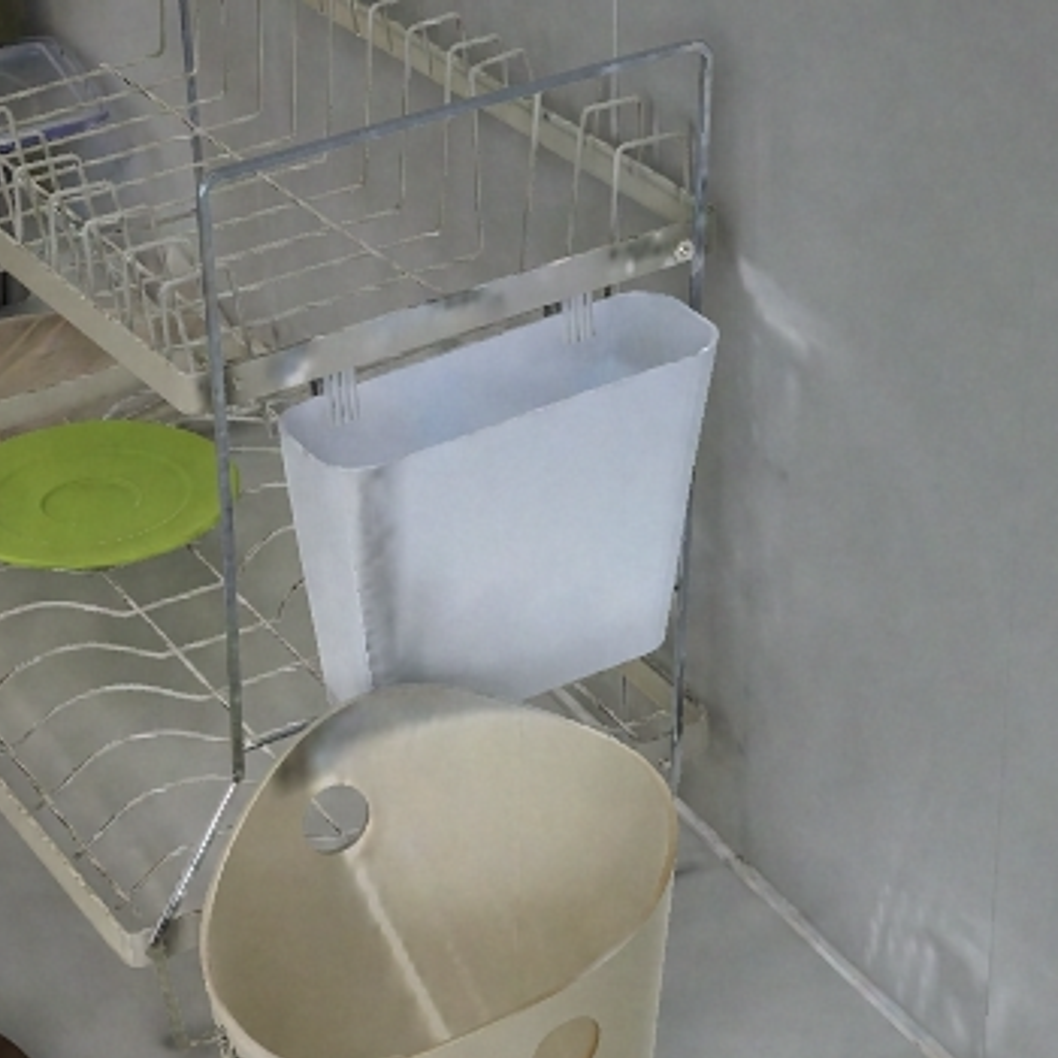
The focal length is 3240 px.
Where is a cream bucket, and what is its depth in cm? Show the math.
Pixel: (427, 1020)
Endpoints: (205, 978), (655, 1027)
Apparent span = sqrt((655 - 205)**2 + (1027 - 978)**2) = 453 px
Real span ~ 14.4 cm
Distance = focal length * real span / apparent span = 3240 * 14.4 / 453 = 103.0 cm
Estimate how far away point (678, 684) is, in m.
1.163
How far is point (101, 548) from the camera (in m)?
1.331
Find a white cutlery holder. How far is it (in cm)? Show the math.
Pixel: (506, 587)
Endpoints: (299, 545), (691, 469)
Apparent span = sqrt((691 - 299)**2 + (545 - 469)**2) = 399 px
Real span ~ 13.4 cm
Distance = focal length * real span / apparent span = 3240 * 13.4 / 399 = 108.8 cm
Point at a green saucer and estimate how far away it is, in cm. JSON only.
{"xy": [140, 509], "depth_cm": 136.3}
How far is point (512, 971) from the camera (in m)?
1.094
